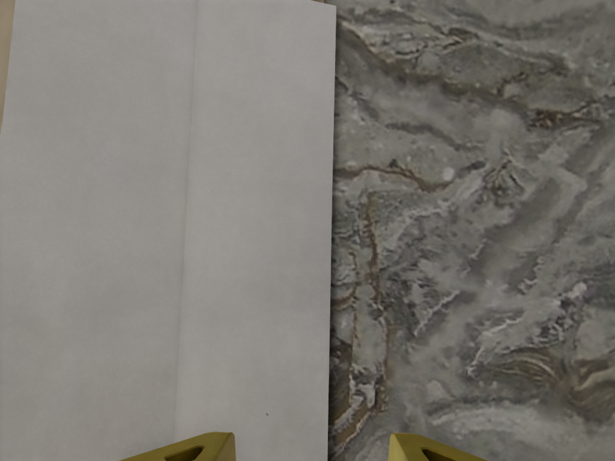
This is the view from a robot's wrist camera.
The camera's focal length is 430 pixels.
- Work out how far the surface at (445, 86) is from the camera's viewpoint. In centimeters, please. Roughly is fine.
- approximately 17 centimetres
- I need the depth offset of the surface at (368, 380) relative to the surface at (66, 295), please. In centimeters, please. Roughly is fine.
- approximately 3 centimetres
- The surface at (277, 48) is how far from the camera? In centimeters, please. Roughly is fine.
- approximately 16 centimetres
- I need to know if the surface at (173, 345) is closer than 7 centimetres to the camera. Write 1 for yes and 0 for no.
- 0
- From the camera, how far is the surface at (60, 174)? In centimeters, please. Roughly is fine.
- approximately 13 centimetres
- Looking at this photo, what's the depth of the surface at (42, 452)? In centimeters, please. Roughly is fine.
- approximately 12 centimetres
